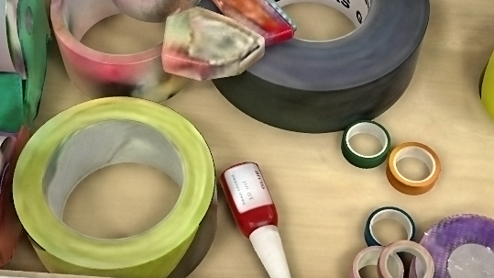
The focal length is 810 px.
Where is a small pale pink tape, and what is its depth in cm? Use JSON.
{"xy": [421, 252], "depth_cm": 48.0}
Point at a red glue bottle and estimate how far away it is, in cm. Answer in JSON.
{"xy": [254, 195], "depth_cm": 49.5}
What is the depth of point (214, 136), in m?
0.538
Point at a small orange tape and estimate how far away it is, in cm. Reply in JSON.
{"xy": [416, 150], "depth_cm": 53.6}
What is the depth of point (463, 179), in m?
0.539
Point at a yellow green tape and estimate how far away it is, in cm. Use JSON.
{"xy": [68, 161], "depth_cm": 48.6}
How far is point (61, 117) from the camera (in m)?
0.478
